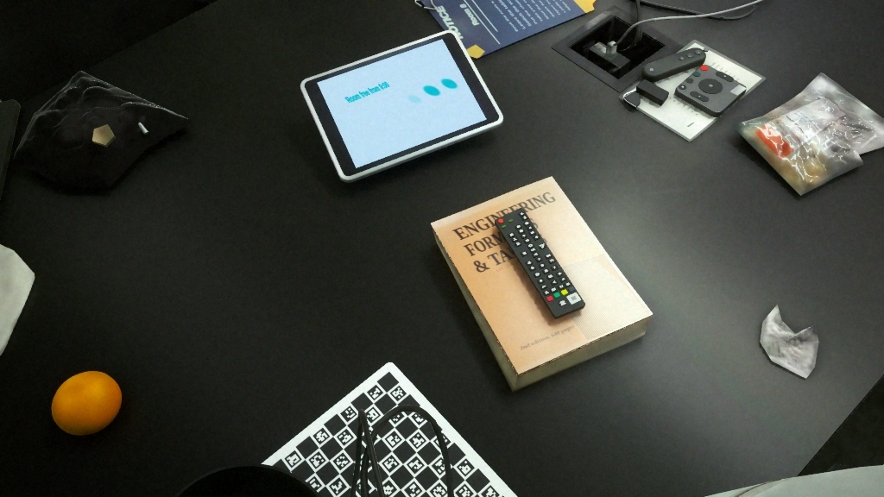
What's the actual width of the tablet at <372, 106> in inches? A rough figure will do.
10 inches

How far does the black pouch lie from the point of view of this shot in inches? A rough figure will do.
Approximately 42 inches.

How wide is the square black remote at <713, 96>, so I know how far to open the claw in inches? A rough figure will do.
Close to 3 inches.

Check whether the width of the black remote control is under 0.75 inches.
nope

